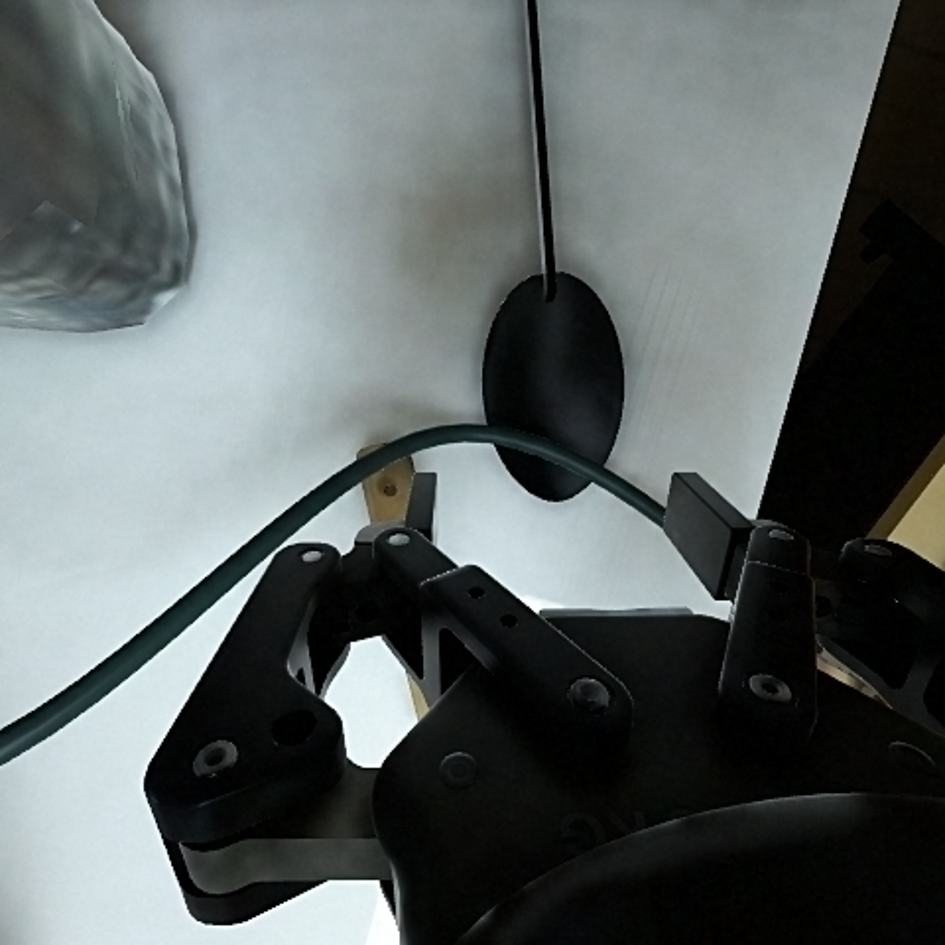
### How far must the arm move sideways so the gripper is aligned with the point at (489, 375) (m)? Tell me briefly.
0.015m to the left, approximately.

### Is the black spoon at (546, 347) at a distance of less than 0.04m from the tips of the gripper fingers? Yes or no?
No.

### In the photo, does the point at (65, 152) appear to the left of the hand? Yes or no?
Yes.

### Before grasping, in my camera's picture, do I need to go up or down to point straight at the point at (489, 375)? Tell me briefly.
Up, toward the point at (489, 375).

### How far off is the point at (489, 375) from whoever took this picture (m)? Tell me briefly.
Depth: 0.238m.

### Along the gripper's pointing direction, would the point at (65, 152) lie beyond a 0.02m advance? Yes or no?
Yes.

